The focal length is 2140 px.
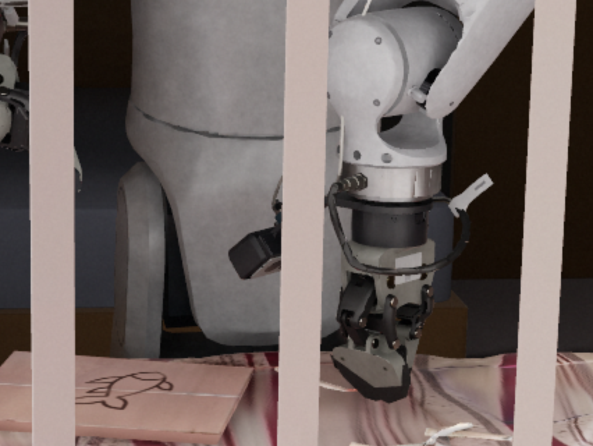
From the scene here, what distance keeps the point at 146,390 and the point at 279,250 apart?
0.514 feet

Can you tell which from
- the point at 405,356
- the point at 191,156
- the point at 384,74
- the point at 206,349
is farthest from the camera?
the point at 206,349

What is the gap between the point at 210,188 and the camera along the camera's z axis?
1.85 meters

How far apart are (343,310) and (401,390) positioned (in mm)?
76

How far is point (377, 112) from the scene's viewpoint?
5.012ft

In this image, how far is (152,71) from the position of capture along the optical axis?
188.2cm

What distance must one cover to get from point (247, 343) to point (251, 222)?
0.413ft

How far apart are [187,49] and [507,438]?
1.545ft

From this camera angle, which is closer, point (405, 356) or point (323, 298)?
point (405, 356)

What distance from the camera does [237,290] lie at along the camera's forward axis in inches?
74.49

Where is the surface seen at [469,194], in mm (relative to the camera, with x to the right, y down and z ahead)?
(128, -21, 1581)

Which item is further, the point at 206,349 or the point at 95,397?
the point at 206,349

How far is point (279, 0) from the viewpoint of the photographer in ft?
5.97

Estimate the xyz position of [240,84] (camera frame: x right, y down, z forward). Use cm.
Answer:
(-4.8, -11.8, 183.9)

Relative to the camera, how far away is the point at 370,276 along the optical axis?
1.58 m

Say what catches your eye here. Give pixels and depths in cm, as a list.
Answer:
- board (124,403): 163.1 cm

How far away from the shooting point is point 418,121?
63.15 inches

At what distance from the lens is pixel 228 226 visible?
1865mm
